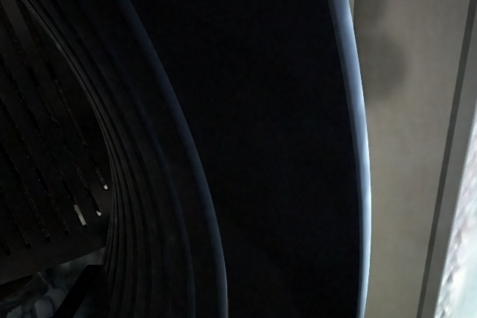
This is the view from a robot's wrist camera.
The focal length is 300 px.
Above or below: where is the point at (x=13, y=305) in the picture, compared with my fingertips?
The point at (x=13, y=305) appears below the fingertips in the picture.
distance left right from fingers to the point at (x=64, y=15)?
Around 0.057 m left.
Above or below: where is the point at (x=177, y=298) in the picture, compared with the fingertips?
The point at (x=177, y=298) appears below the fingertips in the picture.
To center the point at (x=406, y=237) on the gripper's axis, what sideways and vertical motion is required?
Shift 0.257 m right and 0.168 m down.
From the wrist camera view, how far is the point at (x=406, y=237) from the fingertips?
Distance is 0.395 m.
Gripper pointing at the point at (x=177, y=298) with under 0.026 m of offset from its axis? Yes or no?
no
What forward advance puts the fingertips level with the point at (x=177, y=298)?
It's 0.014 m.
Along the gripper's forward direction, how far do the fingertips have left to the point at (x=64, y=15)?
About 0.018 m, forward only.
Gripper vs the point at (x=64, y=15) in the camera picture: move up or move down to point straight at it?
Looks like up.
